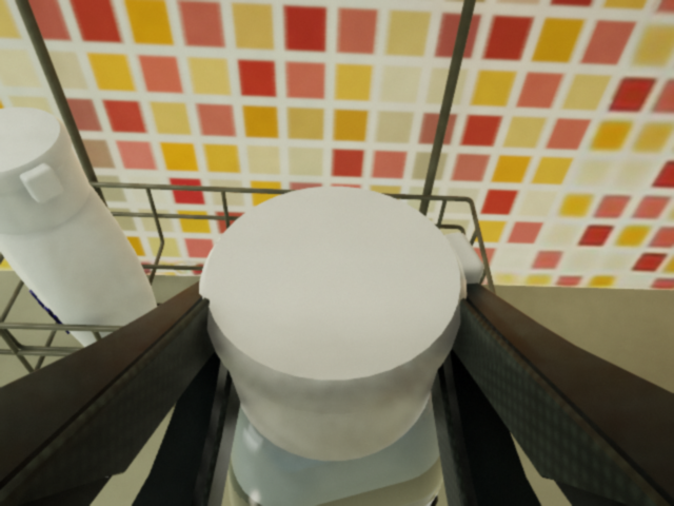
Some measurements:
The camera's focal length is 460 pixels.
closest to claw, the white salt bottle near (x=91, y=278) or the grey wire rack near (x=33, y=32) - The white salt bottle.
